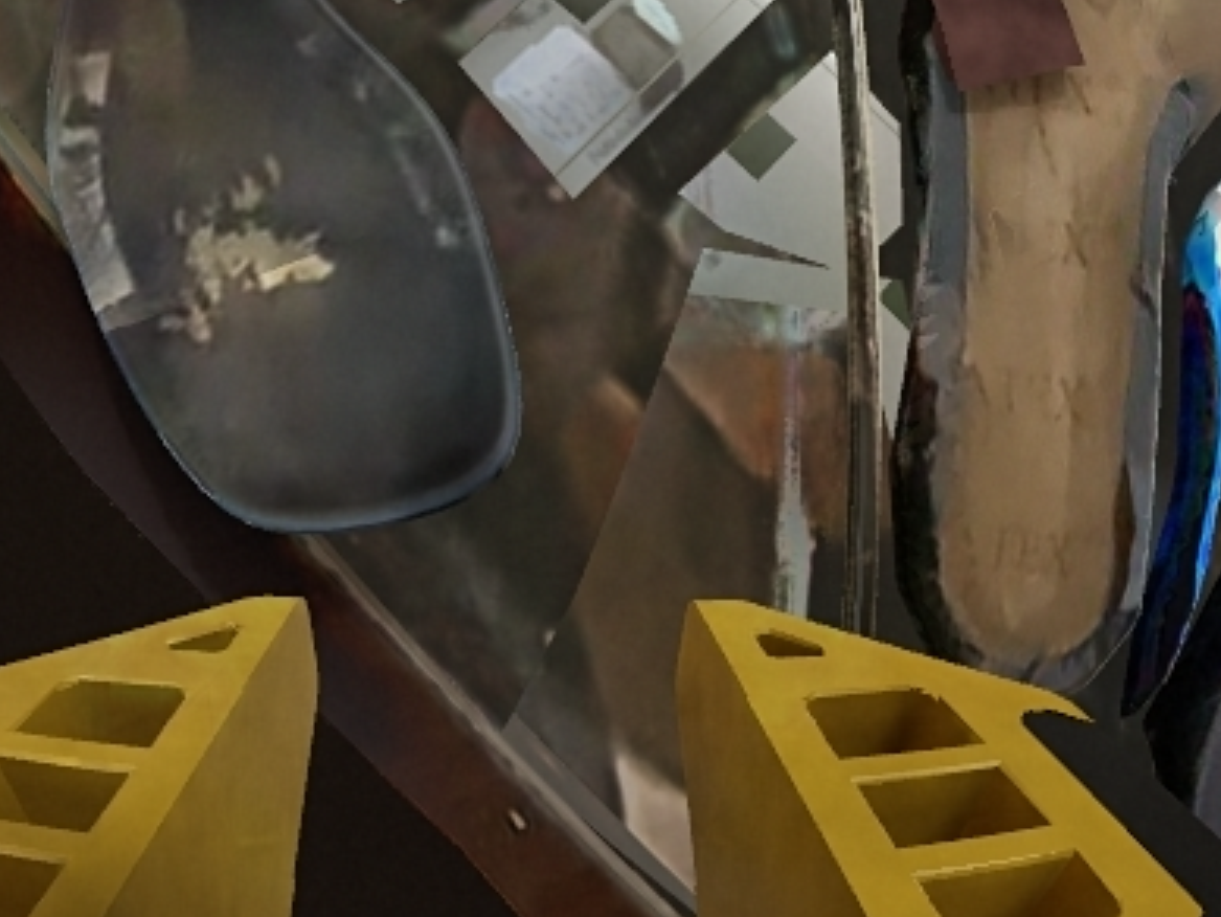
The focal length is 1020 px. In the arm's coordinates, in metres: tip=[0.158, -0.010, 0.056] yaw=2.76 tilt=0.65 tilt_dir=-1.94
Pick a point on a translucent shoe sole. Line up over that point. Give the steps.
Translucent shoe sole: at (249, 136)
Going straight down, the gripper lands at: (502, 560)
Offset right in the image ≈ -0.050 m
Offset up in the image ≈ 0.081 m
Image right, in the arm's axes = (cos(yaw), sin(yaw)) = (cos(2.76), sin(2.76)) = (-0.928, 0.372)
Image up, in the arm's axes = (-sin(yaw), cos(yaw)) = (-0.372, -0.928)
Move = offset right * image right + offset up * image up = -0.050 * (-0.928, 0.372) + 0.081 * (-0.372, -0.928) = (0.016, -0.094) m
Target = tip + move = (0.158, -0.010) + (0.016, -0.094) = (0.174, -0.104) m
Distance to move = sqrt(0.016^2 + (-0.094)^2) = 0.095 m
Lined up to begin with (within 0.02 m)? 0.095 >= 0.02, so no
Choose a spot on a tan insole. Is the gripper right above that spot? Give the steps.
Tan insole: at (1037, 252)
Going straight down, the gripper lands at: (502, 560)
Offset right in the image ≈ 0.107 m
Offset up in the image ≈ 0.057 m
Image right, in the arm's axes = (cos(yaw), sin(yaw)) = (cos(2.76), sin(2.76)) = (-0.928, 0.372)
Image up, in the arm's axes = (-sin(yaw), cos(yaw)) = (-0.372, -0.928)
Move = offset right * image right + offset up * image up = 0.107 * (-0.928, 0.372) + 0.057 * (-0.372, -0.928) = (-0.121, -0.013) m
Target = tip + move = (0.158, -0.010) + (-0.121, -0.013) = (0.037, -0.023) m
Distance to move = sqrt((-0.121)^2 + (-0.013)^2) = 0.122 m
Lined up (within 0.02 m)? 0.122 >= 0.02, so no
